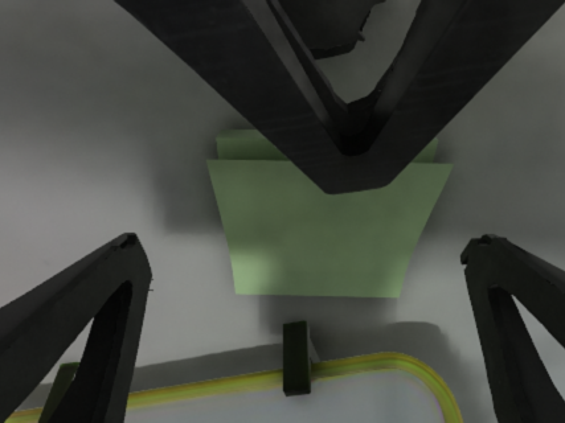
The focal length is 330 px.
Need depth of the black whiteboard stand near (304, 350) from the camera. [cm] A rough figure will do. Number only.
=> 17
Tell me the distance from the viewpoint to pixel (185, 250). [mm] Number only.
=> 154
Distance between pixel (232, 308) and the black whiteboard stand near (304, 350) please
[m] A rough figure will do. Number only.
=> 0.04
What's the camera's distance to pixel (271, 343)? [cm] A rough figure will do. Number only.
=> 19
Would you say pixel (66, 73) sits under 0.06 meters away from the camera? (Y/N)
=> N
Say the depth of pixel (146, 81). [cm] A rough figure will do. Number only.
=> 11
